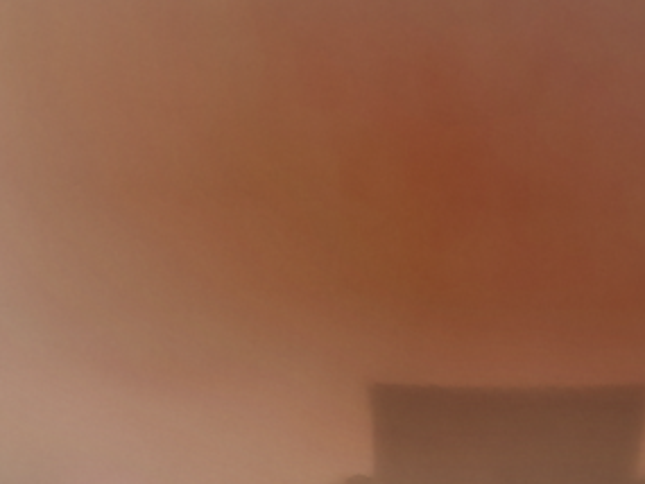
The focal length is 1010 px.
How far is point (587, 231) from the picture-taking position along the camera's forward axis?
0.550 ft

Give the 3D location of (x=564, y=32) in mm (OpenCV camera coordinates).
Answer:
(37, -32, 153)

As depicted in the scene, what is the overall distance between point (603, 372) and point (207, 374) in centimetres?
7.1

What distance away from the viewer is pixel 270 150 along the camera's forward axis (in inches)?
6.50

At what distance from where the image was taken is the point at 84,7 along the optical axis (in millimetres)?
157

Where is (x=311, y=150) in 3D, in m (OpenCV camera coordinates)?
(-0.002, -0.015, 0.165)

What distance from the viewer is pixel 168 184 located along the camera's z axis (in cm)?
16.9

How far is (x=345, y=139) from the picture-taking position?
16.3cm

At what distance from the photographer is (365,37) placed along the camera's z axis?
15.6 centimetres

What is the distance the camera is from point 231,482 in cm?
19.6

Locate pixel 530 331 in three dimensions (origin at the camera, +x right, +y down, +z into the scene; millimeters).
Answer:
(37, 16, 177)

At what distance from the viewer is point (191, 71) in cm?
16.0

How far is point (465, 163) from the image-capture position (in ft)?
0.54

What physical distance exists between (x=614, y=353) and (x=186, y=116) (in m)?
0.09
